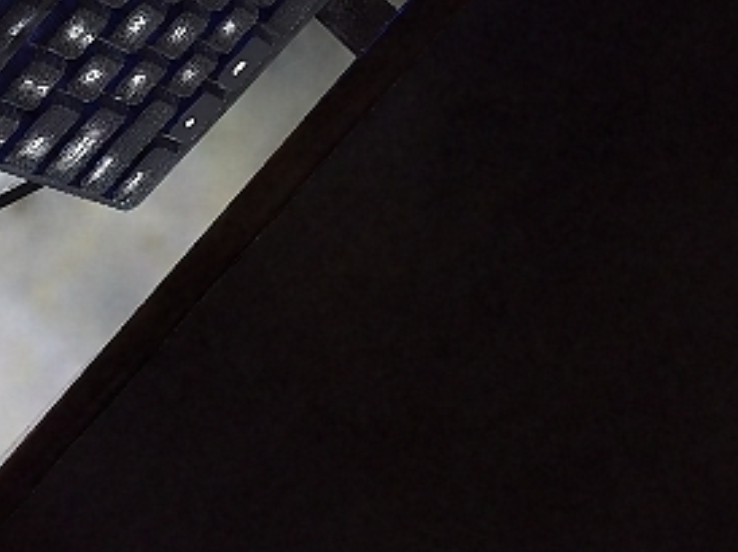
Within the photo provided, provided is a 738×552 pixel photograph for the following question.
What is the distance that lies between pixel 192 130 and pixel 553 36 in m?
0.118

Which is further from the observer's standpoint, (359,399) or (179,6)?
(359,399)

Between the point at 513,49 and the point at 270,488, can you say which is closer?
the point at 513,49

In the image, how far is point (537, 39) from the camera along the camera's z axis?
386 mm

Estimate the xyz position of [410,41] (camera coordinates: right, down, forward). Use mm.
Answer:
(12, -71, 390)

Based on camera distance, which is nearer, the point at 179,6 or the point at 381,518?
the point at 179,6

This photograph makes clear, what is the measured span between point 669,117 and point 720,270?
48 millimetres

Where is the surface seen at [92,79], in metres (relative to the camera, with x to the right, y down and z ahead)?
(-0.078, -0.055, 0.359)

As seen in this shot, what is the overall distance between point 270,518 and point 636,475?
11.7 cm

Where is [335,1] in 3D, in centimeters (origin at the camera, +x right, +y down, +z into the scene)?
(-1.2, -9.4, 44.2)

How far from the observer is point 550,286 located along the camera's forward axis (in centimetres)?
39.6

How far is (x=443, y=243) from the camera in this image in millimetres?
399

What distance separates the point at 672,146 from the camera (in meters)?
0.385

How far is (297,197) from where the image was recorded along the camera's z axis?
0.403m

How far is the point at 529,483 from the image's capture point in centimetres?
40.5

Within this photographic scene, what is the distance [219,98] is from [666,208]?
14.3 centimetres

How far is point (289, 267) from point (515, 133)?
0.267 ft

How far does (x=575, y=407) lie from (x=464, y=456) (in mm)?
38

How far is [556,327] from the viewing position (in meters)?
0.397

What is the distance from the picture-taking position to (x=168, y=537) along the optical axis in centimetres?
42.6

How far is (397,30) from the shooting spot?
0.390 meters
